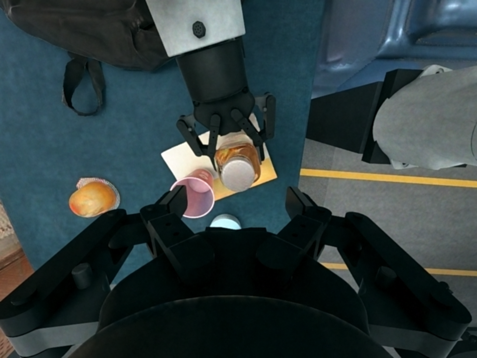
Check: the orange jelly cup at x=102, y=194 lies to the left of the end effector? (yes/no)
yes
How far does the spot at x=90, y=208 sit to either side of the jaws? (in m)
0.308 m left.
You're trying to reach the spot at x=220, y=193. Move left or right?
The spot at x=220, y=193? left.
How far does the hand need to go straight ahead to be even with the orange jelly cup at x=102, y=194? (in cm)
Around 20.3 cm to go.
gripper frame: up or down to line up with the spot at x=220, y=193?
It's down in the gripper's frame.
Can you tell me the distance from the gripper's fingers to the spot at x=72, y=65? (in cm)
My estimate: 39.1 cm.
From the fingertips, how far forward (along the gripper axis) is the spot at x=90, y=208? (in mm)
I'd say 179 mm.
